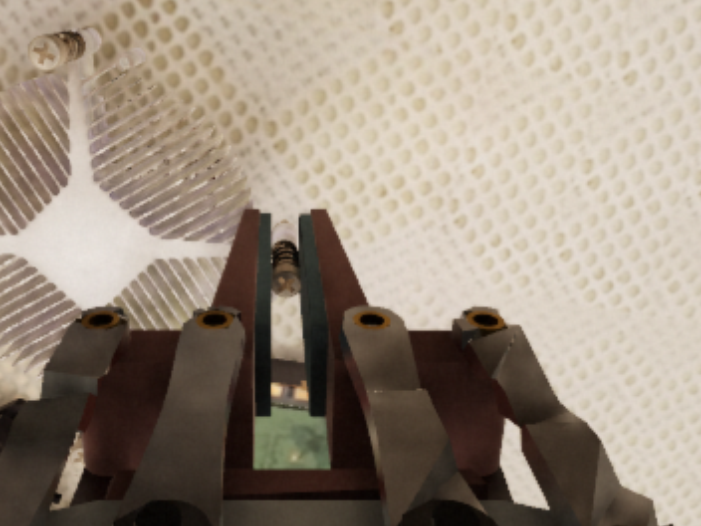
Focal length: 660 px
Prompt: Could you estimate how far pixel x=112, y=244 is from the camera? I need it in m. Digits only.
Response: 0.171

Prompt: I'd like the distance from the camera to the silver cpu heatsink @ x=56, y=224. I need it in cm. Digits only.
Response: 16.8

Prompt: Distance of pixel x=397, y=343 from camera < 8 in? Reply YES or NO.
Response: YES

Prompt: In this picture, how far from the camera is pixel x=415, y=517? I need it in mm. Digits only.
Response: 71

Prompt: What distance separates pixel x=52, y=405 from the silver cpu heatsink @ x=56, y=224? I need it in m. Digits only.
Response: 0.097

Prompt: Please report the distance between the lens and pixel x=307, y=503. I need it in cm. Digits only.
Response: 7.9

